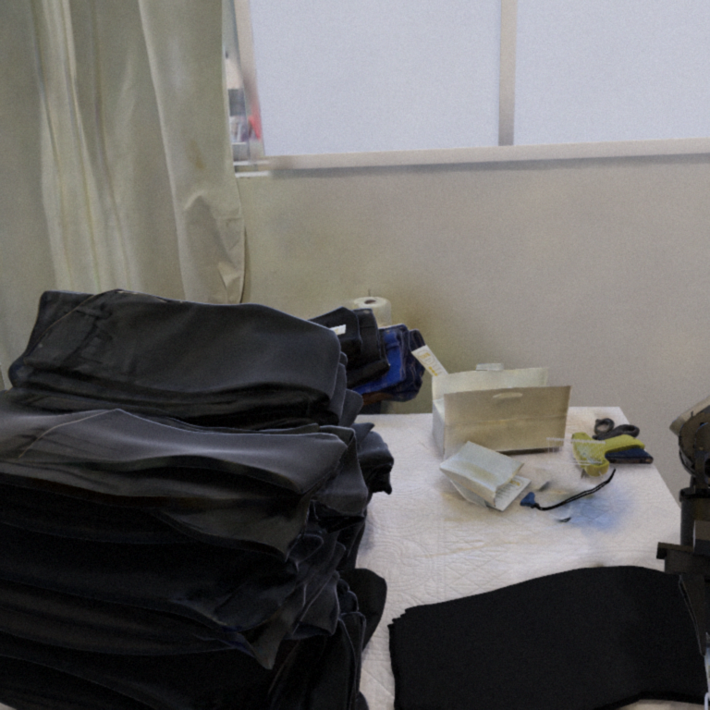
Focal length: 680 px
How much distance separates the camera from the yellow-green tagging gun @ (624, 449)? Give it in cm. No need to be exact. 121
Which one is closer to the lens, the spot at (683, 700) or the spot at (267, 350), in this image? spot at (683, 700)
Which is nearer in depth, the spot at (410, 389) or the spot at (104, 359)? spot at (104, 359)
